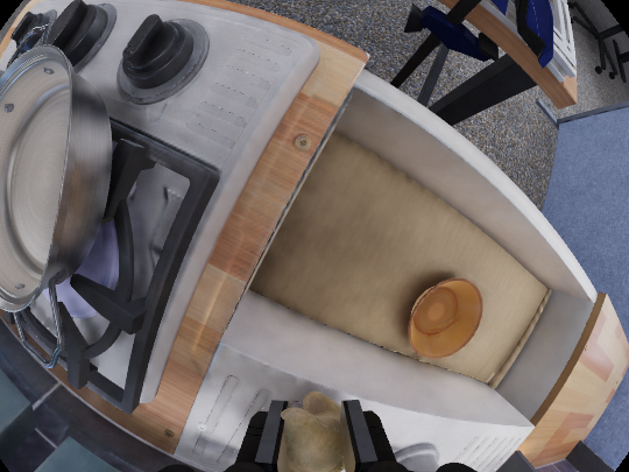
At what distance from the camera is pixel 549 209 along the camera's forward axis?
25.26 inches

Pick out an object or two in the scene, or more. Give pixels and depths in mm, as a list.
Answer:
- stove knob [157,65]: 78 mm
- silver metal pot [51,148]: 68 mm
- orange-brown bowl [452,307]: 223 mm

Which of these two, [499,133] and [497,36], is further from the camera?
[499,133]

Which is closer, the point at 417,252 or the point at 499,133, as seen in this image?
the point at 417,252

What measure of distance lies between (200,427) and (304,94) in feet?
0.621

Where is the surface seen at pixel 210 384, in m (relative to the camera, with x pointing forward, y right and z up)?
(0.115, -0.055, -0.078)

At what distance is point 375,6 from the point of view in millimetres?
601

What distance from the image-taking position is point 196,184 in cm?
8.6

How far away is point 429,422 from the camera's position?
130 mm

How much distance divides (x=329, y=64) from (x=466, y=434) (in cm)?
26.1

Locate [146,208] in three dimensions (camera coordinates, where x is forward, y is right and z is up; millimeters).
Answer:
(94, -71, 12)

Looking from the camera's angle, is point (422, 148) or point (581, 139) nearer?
point (422, 148)

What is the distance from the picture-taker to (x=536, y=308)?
0.763ft

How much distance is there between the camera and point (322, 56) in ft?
0.347

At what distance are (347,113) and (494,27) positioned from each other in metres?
0.151

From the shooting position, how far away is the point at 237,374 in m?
0.115

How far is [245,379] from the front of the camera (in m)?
0.116

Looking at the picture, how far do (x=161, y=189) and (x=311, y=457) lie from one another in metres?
0.118
